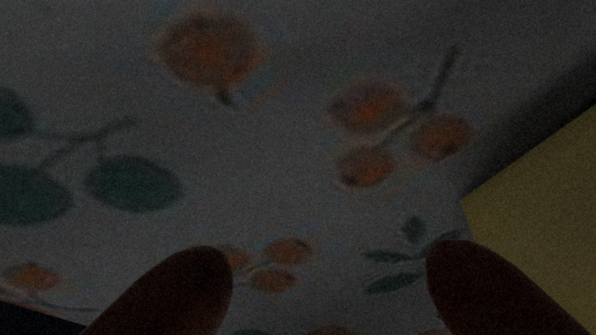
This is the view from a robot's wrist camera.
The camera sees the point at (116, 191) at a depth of 7.8 in.
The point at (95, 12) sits 5.7 in from the camera.
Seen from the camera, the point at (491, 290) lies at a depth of 3.3 in.
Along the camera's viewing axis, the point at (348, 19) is 6.1 in out.
